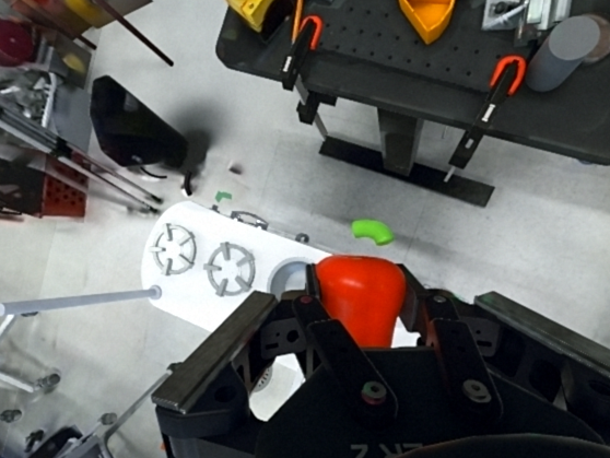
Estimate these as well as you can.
fingertip distance (the orange yellow wedge dish at (429, 7)) ... 0.427m
fingertip distance (the black orange clamp at (305, 43)) ... 0.413m
fingertip distance (the grey cylinder at (569, 44)) ... 0.371m
